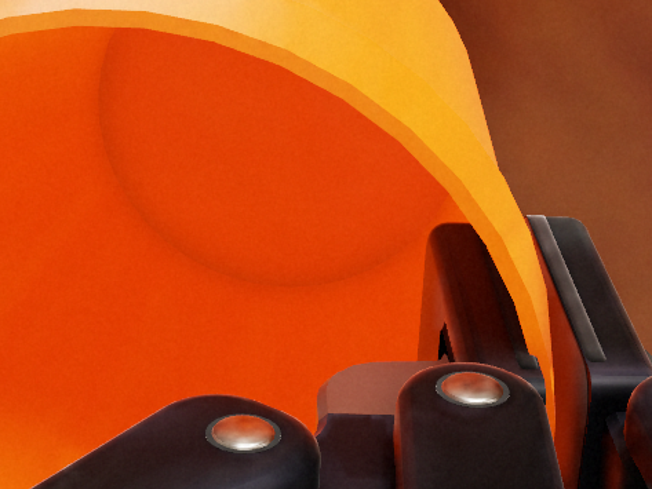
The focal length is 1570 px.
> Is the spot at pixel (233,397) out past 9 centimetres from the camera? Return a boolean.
true
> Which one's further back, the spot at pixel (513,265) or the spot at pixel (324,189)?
the spot at pixel (324,189)
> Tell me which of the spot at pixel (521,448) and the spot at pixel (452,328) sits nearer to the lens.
the spot at pixel (521,448)
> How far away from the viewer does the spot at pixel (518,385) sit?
13 centimetres
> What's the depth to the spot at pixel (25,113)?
20 centimetres
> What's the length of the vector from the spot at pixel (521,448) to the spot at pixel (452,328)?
3 centimetres
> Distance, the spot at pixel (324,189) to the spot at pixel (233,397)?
11 centimetres
